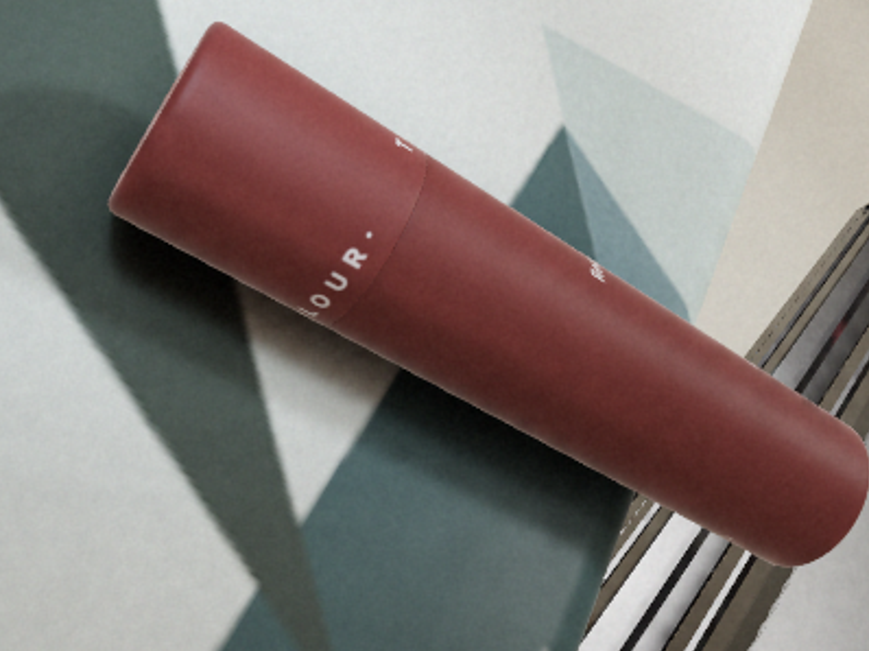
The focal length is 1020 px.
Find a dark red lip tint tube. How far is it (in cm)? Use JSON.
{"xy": [688, 398], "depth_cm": 12.3}
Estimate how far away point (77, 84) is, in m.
0.114
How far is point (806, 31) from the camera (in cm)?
127.1
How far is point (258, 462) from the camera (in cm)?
11.1
